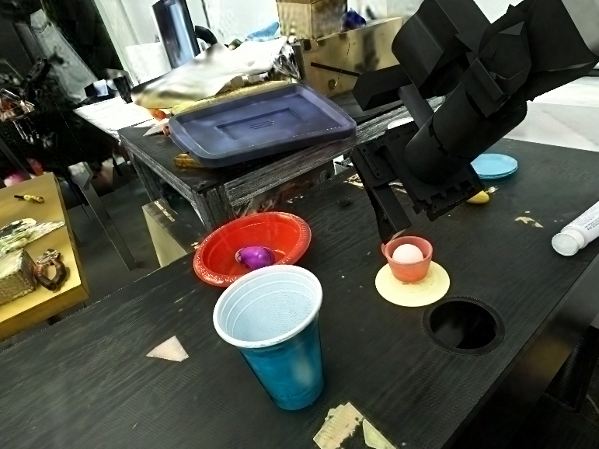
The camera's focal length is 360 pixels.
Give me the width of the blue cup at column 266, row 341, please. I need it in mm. 89 millimetres, roughly.
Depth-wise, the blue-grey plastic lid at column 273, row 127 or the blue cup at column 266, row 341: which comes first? Pretty sure it's the blue cup.
